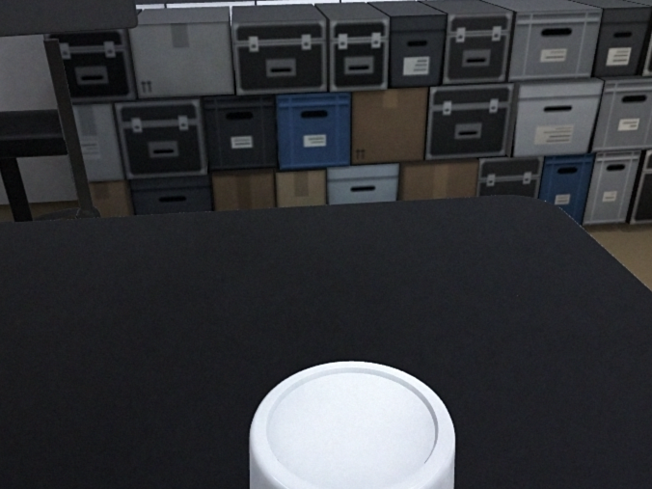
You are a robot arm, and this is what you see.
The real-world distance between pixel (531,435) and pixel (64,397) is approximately 301 millimetres.
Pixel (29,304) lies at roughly 521 millimetres from the camera.
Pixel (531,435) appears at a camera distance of 383 millimetres.
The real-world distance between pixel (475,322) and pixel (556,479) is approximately 156 millimetres.
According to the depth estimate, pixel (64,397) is 416 millimetres from the camera.
